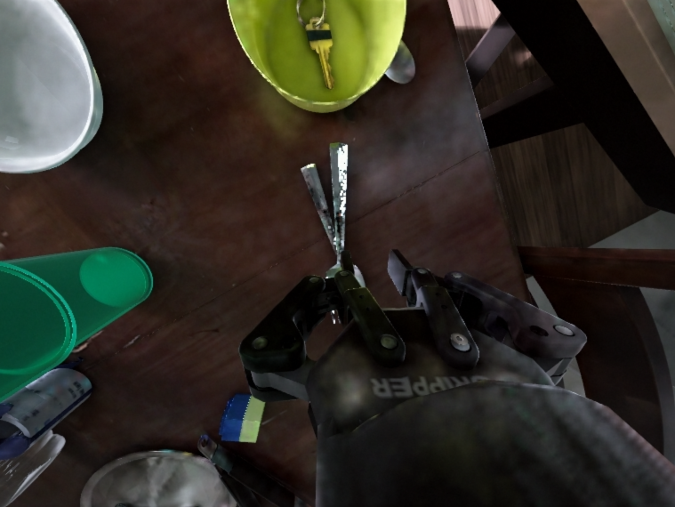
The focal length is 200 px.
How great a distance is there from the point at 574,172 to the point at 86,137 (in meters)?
1.713

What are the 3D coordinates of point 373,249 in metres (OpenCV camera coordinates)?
(0.040, -0.006, 0.229)

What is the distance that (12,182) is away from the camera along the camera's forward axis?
17.8cm

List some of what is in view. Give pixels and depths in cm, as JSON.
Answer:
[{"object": "black utensils", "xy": [244, 476], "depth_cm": 26.6}, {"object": "silver fork", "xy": [341, 169], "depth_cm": 19.9}, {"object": "key", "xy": [316, 42], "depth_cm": 17.0}, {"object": "silver utensil", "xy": [316, 195], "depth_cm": 20.2}, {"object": "yellow green bowl", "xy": [257, 29], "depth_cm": 16.0}]

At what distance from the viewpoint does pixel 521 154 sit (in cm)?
99.3

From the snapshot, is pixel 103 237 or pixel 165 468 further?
pixel 165 468

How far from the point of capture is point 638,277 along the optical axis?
7.41 inches

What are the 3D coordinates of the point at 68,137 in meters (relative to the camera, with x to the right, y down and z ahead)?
(-0.231, -0.101, 0.171)

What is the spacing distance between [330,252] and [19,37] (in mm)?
299

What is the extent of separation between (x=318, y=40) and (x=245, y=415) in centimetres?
38.3

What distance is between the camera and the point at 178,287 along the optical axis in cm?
21.6

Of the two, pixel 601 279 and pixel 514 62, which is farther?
pixel 514 62

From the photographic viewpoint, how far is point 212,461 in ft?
0.832

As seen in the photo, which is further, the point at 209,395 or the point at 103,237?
the point at 209,395

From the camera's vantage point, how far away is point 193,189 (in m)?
0.194

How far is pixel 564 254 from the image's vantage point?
228mm

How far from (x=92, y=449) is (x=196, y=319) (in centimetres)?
22.7

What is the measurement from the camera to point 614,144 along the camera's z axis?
0.970ft
